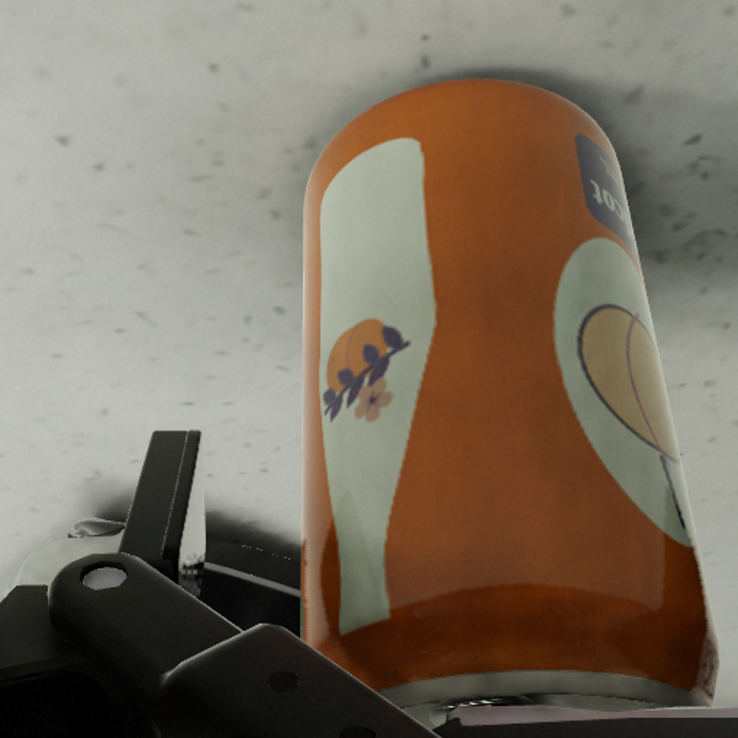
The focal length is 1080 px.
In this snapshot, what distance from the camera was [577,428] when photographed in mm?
142

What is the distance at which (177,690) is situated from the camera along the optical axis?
0.093m

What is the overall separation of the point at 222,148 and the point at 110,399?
3.51 inches

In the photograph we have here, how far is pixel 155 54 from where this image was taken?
0.177m

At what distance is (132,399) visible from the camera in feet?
0.856

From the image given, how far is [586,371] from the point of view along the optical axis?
148 millimetres

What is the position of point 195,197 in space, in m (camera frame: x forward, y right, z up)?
(0.204, -0.033, 0.032)

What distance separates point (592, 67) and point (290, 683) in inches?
5.00

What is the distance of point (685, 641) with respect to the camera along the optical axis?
134 millimetres

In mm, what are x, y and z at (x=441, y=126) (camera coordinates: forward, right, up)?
(172, 11, 38)

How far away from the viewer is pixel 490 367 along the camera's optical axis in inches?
5.75

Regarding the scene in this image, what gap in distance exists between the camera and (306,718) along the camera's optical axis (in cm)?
8.7

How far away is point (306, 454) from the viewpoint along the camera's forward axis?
16.2 centimetres

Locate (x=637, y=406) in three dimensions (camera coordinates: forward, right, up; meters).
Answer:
(0.150, 0.036, -0.005)
